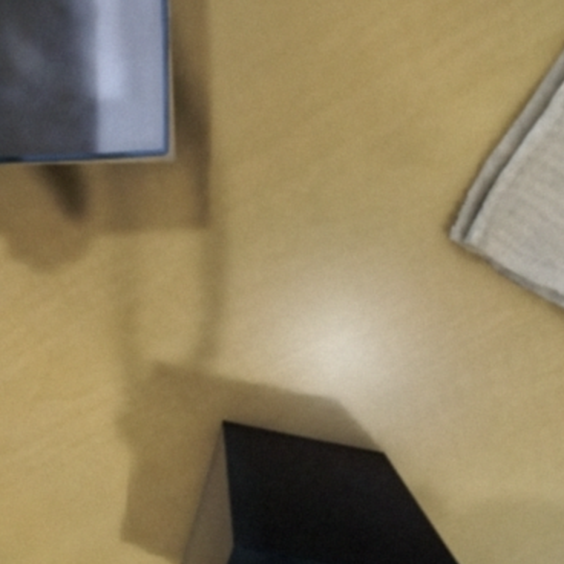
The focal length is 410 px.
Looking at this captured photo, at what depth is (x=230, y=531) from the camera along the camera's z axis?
167 mm

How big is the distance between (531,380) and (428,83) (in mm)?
190

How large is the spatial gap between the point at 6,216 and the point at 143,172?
0.079 m

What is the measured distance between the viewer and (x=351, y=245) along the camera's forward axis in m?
0.254

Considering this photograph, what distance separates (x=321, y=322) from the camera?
26.0 centimetres

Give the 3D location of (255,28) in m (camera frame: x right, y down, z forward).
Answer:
(-0.018, -0.108, 0.224)

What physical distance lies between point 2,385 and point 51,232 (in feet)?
0.349

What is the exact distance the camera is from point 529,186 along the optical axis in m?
0.254

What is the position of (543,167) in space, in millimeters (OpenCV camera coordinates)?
(121, -46, 252)

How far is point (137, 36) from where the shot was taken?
0.212 meters

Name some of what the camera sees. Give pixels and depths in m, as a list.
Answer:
- black box [285, 532]: 0.176 m

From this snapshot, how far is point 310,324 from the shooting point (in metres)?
0.259

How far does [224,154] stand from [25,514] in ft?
0.943

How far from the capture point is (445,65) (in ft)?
0.803

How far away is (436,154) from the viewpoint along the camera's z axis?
0.829 feet
